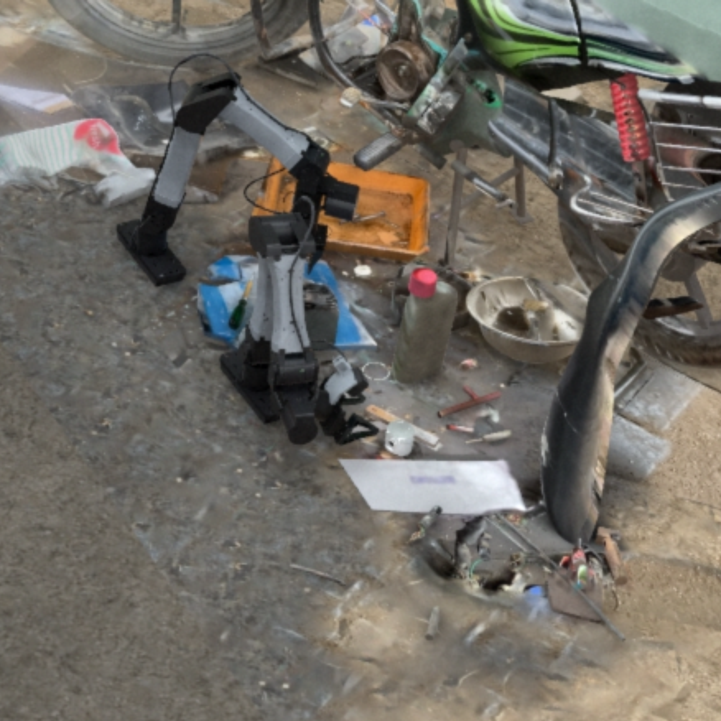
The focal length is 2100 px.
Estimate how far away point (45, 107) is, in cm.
470.0
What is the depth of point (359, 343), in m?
4.258
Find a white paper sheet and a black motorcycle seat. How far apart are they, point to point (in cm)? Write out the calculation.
White paper sheet: pixel (427, 489), depth: about 397.7 cm
Black motorcycle seat: pixel (563, 453), depth: about 395.8 cm
Difference across the image: about 26.7 cm
Depth difference = 397.7 - 395.8 = 1.9 cm
Distance = sqrt(difference across the image^2 + depth difference^2) = sqrt(26.7^2 + 1.9^2) = 26.8 cm
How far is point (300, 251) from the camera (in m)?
3.772
